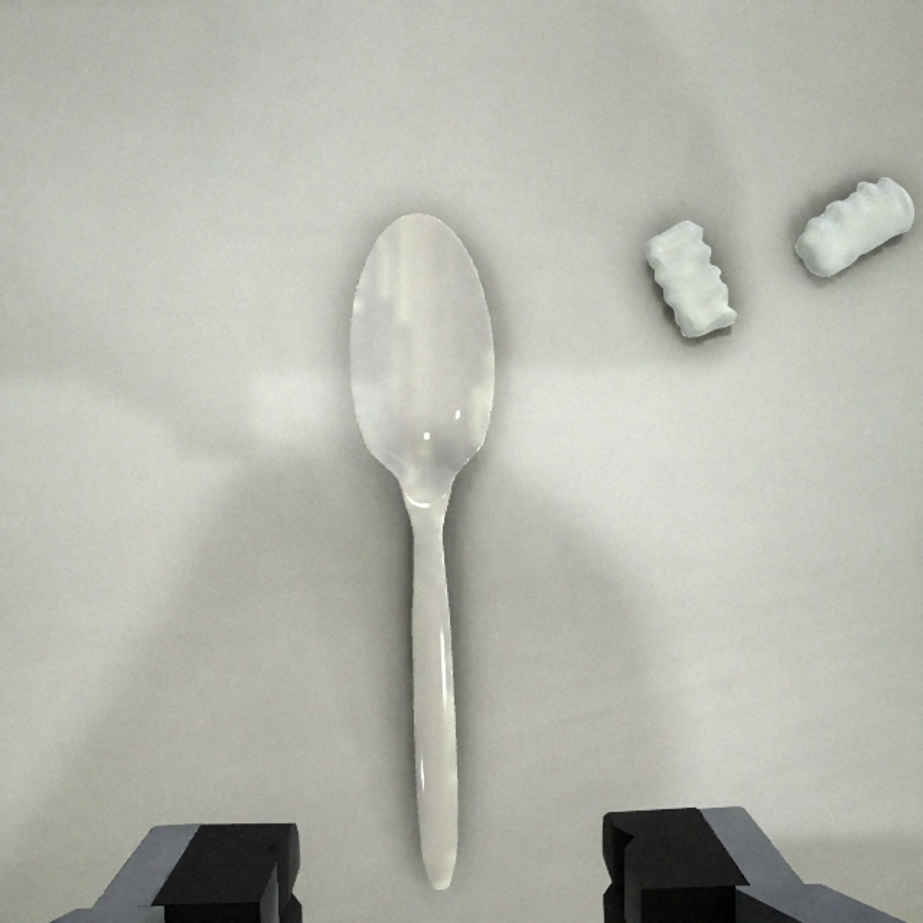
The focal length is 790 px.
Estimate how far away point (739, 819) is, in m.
0.080
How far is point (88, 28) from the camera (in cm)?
17.3
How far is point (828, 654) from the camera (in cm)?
17.9
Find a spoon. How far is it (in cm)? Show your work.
Location: (444, 330)
Edges: (421, 213), (421, 852)
Apparent span = 852 - 213 = 639 px
Physical span: about 14.0 cm
Depth = focal length * physical span / apparent span = 790 * 14.0 / 639 = 17.3 cm
